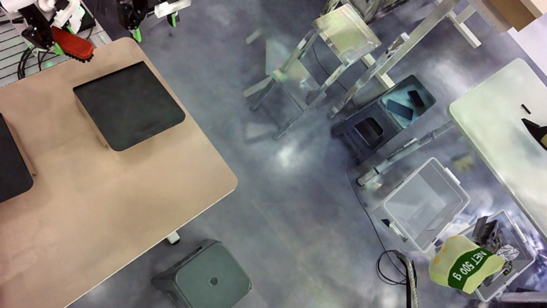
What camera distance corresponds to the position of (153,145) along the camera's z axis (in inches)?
44.85

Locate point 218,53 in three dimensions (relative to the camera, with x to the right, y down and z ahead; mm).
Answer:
(-339, -617, 2382)

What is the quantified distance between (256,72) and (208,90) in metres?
0.337

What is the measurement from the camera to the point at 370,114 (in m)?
2.124

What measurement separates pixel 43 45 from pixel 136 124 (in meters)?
0.280

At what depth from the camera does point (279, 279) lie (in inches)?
79.07

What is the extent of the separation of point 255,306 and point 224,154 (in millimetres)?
808

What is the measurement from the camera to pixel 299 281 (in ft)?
6.675

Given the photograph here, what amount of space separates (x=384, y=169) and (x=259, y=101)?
893 millimetres

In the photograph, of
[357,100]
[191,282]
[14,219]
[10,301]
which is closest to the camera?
[10,301]

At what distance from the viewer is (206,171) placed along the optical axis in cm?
115.8

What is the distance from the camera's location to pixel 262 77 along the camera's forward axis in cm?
241.3

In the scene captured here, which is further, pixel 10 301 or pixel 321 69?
pixel 321 69

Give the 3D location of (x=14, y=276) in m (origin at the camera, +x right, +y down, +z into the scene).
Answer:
(-0.620, 0.292, 0.929)

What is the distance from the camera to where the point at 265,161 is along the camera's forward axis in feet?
7.285

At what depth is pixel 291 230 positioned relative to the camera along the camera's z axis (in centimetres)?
212.1

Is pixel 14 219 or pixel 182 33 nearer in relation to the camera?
pixel 14 219
